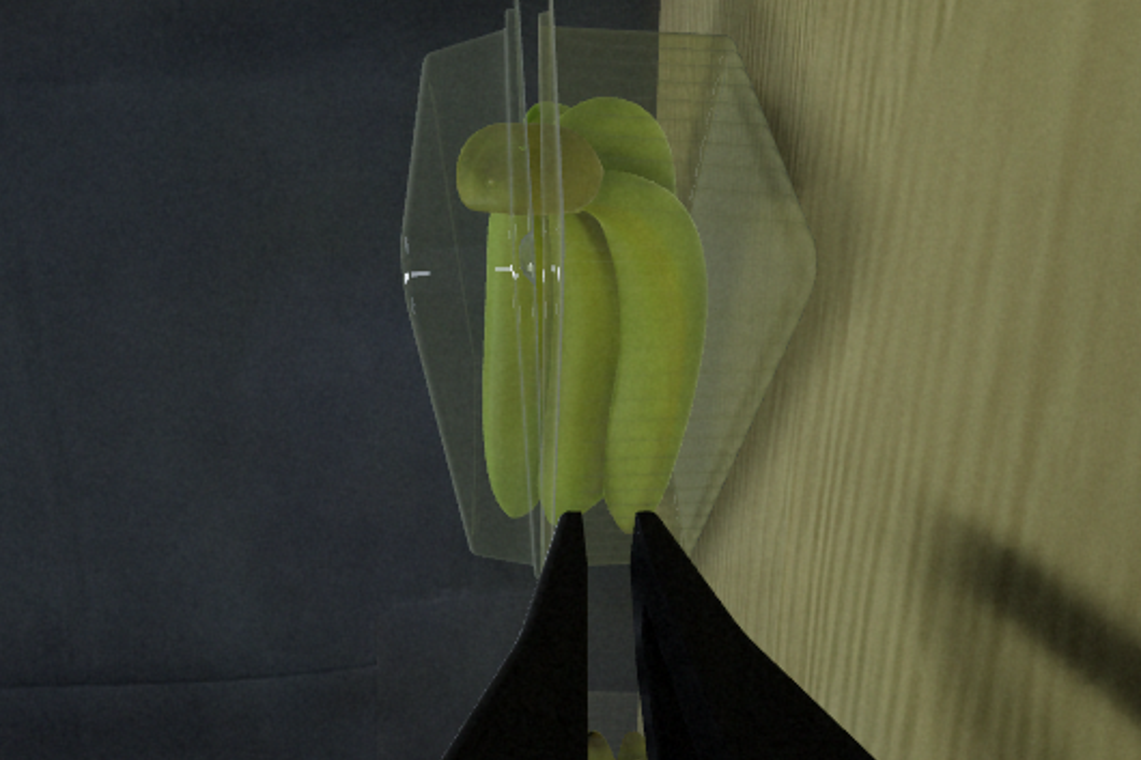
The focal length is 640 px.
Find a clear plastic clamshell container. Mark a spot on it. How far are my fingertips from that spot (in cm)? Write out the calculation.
Where the fingertips would meet: at (607, 536), depth ~ 11.1 cm
Clear plastic clamshell container: at (659, 153), depth ~ 16.7 cm
Forward = object depth - fingertip depth = 16.7 - 11.1 = 5.6 cm
Right of the fingertips ~ 1.9 cm
Down from the fingertips ~ -9.0 cm
Straight-line distance = sqrt(forward**2 + right**2 + down**2) = sqrt(5.6**2 + 1.9**2 + (-9.0)**2) = 10.8 cm
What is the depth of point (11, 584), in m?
0.461
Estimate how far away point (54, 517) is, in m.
0.452
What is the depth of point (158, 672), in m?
0.463
